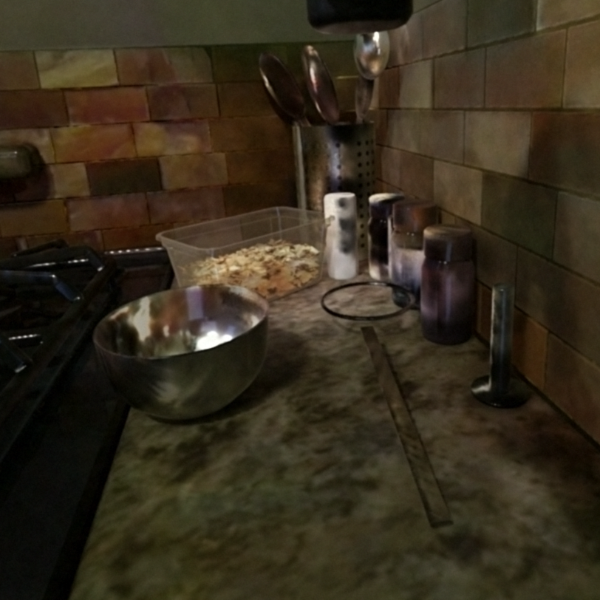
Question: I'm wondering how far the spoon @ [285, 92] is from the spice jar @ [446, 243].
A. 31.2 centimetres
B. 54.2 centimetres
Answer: A

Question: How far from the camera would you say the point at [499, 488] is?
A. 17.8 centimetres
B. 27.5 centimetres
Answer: B

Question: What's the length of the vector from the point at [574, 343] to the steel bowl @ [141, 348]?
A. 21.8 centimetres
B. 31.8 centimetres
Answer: B

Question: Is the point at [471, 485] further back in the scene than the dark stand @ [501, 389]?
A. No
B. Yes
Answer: A

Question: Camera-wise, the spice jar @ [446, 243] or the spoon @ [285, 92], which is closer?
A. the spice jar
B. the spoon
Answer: A

